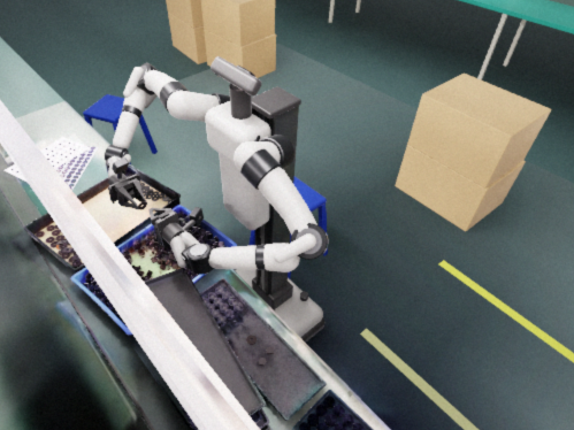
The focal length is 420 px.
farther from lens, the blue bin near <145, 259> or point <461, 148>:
Point <461, 148>.
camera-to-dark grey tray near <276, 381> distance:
1.12 metres.
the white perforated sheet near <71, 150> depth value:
1.83 metres.
